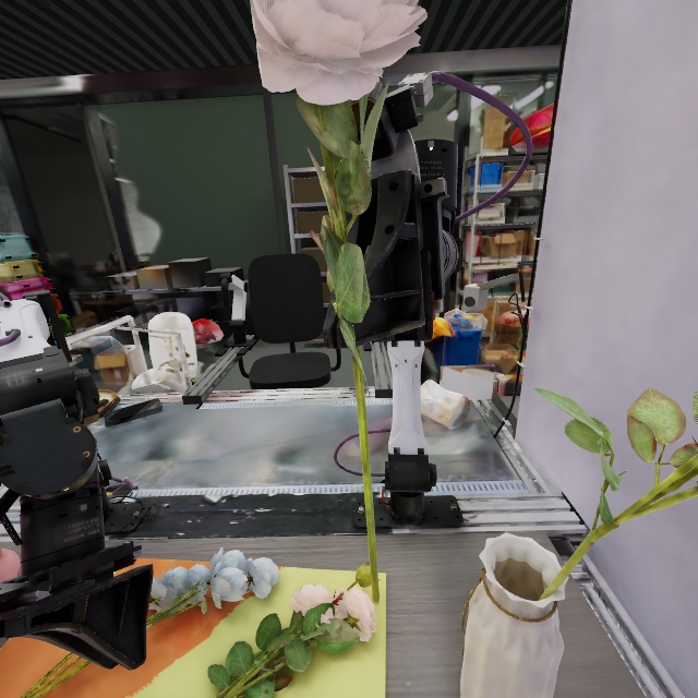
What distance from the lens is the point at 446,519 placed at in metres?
0.649

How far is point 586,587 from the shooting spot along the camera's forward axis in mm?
544

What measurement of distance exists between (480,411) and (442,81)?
2.907 feet

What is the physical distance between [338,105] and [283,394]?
3.481ft

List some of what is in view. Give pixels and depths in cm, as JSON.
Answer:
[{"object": "blue flower stem", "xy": [166, 603], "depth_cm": 51.3}, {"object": "pale pink rose stem", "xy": [313, 33], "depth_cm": 14.3}]

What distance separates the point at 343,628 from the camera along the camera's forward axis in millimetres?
463

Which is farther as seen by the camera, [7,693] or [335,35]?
[7,693]

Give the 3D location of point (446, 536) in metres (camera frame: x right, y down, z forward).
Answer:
(0.173, 0.331, 0.628)

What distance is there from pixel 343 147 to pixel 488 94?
0.658 feet

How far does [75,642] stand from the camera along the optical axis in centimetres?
30.8

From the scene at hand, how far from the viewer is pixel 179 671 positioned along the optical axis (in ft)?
1.485

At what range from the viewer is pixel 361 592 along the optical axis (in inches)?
19.58

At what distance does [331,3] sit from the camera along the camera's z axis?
13.9 centimetres

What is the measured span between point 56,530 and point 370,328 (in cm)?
31.4

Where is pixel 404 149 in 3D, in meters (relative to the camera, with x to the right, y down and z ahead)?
(0.039, -0.140, 0.249)

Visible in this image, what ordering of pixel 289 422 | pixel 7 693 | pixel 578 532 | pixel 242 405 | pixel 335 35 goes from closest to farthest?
pixel 335 35 < pixel 7 693 < pixel 578 532 < pixel 289 422 < pixel 242 405

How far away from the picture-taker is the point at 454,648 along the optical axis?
1.525 feet

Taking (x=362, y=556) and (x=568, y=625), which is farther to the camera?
(x=362, y=556)
